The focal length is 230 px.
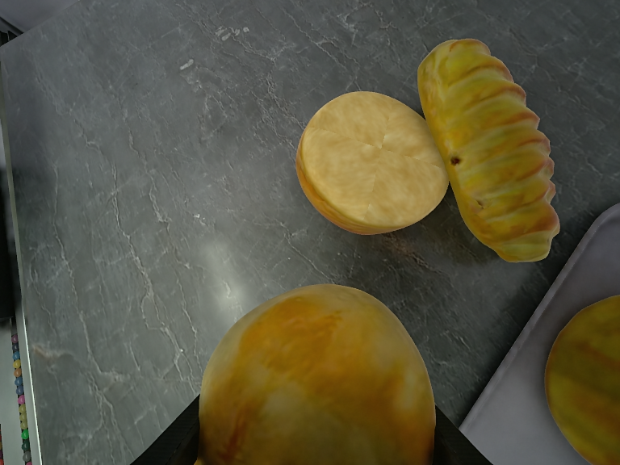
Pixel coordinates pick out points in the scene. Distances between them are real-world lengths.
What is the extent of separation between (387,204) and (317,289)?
0.07 m

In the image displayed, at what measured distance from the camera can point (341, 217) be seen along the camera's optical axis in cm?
13.2

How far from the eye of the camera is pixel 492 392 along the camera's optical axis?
14.6 cm

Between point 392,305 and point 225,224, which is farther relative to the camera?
point 225,224

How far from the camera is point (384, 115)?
144mm

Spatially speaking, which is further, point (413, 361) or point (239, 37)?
point (239, 37)

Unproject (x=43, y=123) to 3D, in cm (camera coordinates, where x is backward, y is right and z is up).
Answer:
(-25.9, -29.7, 12.1)

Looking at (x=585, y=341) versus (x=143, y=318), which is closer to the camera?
(x=585, y=341)

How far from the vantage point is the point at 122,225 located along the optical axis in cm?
21.8

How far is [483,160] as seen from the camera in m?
0.12

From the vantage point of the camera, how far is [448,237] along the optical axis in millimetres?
167

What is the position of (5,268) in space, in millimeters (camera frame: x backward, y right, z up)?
(-236, -311, -37)

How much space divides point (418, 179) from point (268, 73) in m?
0.18

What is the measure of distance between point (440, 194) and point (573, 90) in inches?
5.70

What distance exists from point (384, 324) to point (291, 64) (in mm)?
236

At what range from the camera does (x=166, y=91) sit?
235 mm

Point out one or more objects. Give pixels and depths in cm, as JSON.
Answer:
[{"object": "long striped bread roll", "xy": [513, 198], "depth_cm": 11.7}, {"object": "round bun", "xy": [391, 161], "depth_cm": 13.6}]

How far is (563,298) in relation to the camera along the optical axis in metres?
0.15
